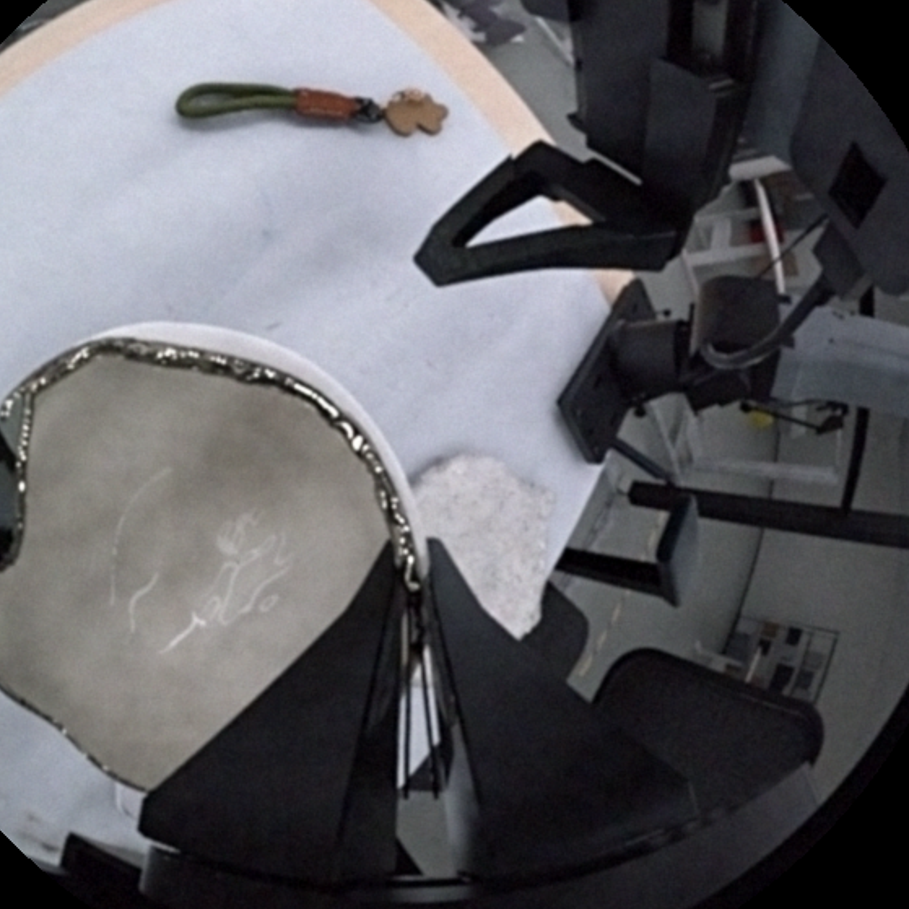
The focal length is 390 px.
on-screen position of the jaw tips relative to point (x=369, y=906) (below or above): above
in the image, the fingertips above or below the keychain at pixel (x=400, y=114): below
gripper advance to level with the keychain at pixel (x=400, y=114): 19 centimeters
